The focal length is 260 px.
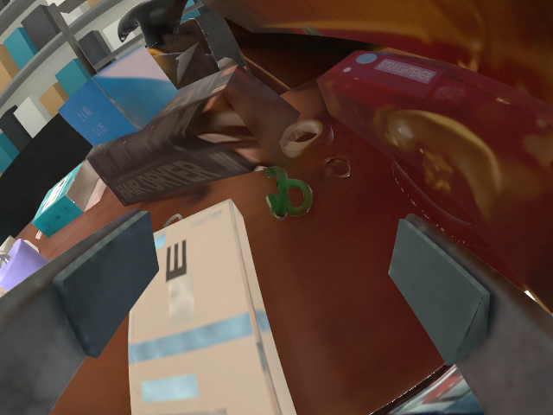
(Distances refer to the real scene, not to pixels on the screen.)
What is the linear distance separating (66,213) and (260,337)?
410 mm

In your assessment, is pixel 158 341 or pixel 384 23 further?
pixel 158 341

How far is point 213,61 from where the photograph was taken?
0.970ft

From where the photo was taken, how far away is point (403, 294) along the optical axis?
0.07 metres

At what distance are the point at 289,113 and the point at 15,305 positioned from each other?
27.8 cm

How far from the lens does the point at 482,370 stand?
34mm

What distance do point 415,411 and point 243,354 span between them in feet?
1.36

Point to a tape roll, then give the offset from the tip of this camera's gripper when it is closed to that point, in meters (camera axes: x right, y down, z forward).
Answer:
[315,143], offset (0.036, -0.070, 0.150)

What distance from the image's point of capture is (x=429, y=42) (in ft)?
0.27

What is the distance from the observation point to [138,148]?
22.4 cm

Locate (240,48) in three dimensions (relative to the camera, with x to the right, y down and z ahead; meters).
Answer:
(-0.045, -0.199, 0.289)

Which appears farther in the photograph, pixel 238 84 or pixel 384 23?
pixel 238 84

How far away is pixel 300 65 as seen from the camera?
0.33m

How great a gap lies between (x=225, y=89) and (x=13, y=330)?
0.682 feet

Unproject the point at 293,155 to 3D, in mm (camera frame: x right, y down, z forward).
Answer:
(16, -48, 241)

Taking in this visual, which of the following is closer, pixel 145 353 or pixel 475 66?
pixel 475 66

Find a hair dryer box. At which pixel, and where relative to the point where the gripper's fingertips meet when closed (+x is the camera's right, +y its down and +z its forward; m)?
(237,129), offset (-0.031, -0.077, 0.130)

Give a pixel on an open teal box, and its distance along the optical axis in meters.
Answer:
(54, 211), 0.333 meters

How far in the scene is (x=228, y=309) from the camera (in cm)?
13.9

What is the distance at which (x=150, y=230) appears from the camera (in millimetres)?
77
